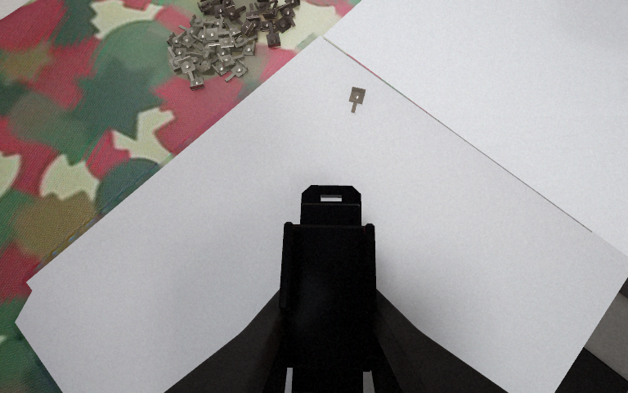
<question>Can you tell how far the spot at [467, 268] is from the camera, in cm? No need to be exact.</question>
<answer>roughly 15 cm</answer>
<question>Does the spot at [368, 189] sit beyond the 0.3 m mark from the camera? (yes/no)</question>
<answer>no</answer>
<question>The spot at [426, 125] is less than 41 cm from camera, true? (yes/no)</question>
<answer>yes</answer>
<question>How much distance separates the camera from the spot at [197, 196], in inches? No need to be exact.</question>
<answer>roughly 7 in</answer>
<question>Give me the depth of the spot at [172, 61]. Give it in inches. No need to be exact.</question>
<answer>roughly 8 in</answer>
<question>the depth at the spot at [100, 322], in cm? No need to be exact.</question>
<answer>roughly 15 cm</answer>
